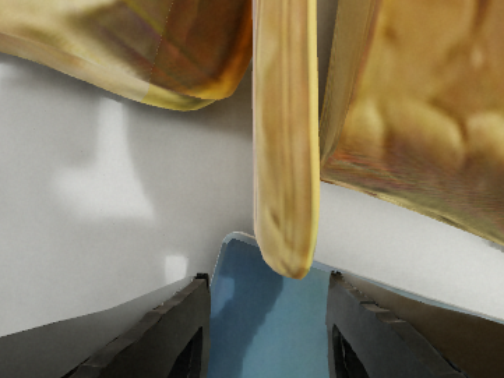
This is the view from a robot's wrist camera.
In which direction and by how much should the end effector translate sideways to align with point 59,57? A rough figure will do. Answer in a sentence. Relative to the jaws, the side-to-side position of point 59,57 is 8 cm to the left.
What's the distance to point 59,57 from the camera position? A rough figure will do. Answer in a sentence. Point 59,57 sits 12 cm from the camera.
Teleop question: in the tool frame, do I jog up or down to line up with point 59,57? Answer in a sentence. To aim directly at point 59,57, the end effector must shift, in its own frame, up.
